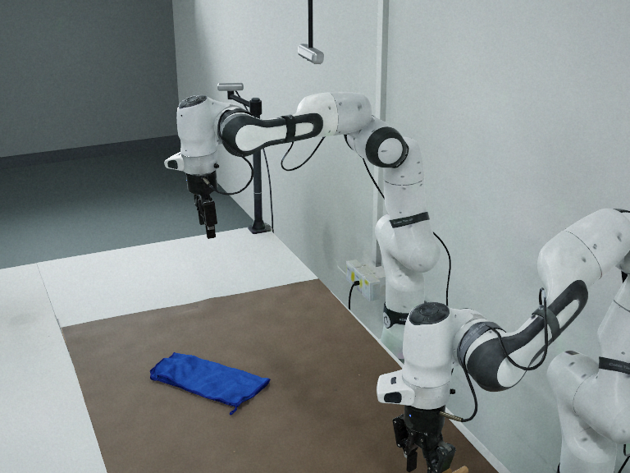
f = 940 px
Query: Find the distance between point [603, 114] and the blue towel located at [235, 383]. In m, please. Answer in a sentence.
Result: The distance is about 1.18 m.
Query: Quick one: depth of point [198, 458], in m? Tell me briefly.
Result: 2.11 m.
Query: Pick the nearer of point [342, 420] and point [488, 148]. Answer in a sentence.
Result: Point [342, 420] is closer.
